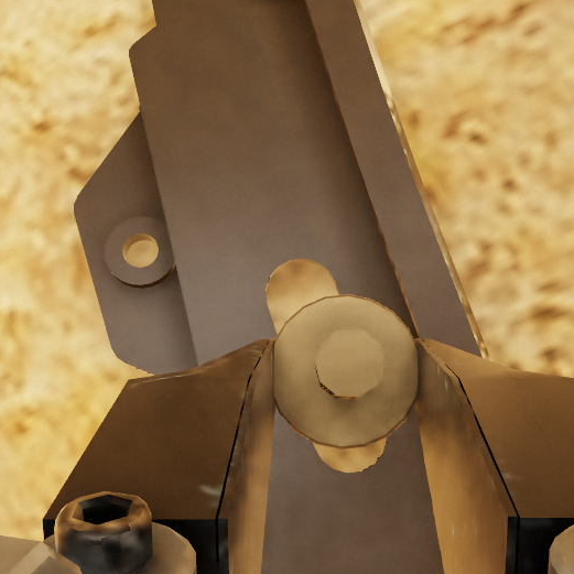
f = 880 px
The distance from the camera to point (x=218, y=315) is 19 centimeters.
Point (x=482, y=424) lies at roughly 7 centimeters from the camera.
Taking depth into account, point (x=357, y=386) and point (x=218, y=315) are 10 centimeters apart.
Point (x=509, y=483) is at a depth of 6 centimeters.
